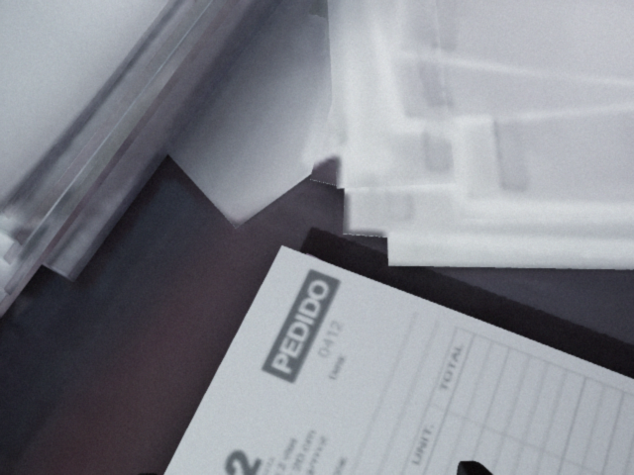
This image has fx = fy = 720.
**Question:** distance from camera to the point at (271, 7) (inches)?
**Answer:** Roughly 11.0 inches.

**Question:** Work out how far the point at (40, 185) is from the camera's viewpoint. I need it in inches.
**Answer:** 8.5 inches, roughly.

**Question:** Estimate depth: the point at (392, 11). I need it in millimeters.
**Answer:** Depth: 268 millimeters.

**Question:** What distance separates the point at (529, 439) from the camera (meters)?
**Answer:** Maybe 0.203 meters.

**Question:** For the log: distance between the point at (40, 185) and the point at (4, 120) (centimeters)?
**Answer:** ~2.3 centimeters

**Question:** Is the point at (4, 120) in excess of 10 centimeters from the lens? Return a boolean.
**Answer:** True

